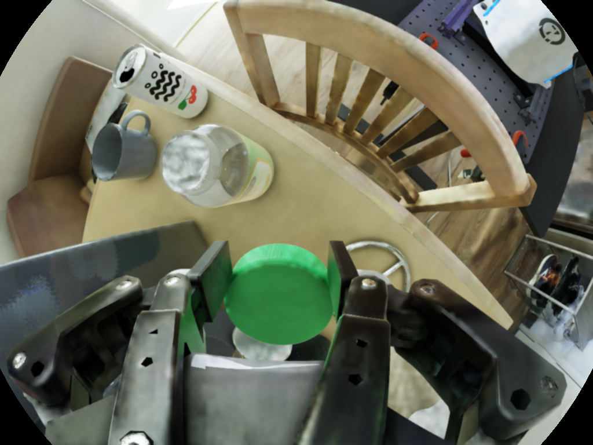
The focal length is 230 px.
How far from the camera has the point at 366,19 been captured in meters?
0.161

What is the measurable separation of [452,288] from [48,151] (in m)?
1.387

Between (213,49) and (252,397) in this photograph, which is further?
(213,49)

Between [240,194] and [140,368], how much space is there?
18.6cm

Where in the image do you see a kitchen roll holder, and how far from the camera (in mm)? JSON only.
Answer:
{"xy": [358, 244], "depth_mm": 295}

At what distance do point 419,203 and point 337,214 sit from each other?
0.278 metres

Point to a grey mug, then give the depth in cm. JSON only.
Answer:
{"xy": [117, 159], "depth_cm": 29.8}

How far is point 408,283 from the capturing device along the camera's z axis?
29.4 cm

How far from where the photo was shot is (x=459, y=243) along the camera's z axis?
39.72 inches

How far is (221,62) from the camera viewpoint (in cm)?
100.6

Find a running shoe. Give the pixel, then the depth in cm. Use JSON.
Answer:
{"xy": [544, 270], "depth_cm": 69.4}

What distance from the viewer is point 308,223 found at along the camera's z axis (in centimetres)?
30.7

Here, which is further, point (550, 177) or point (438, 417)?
point (550, 177)

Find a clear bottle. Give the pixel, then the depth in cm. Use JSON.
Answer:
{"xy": [222, 156], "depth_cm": 17.0}

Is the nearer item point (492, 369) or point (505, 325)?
point (492, 369)

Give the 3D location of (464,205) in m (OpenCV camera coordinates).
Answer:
(0.279, -0.027, 0.307)

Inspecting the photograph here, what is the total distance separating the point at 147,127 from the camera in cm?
28.5

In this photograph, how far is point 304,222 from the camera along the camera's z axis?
12.09 inches

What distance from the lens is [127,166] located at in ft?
0.843

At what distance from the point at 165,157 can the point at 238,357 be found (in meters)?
0.340

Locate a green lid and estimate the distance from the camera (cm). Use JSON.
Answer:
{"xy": [286, 314], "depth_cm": 11.1}

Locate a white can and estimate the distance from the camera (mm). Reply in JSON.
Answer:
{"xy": [171, 82], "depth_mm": 201}

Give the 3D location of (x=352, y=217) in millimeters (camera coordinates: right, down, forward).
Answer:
(75, -7, 298)
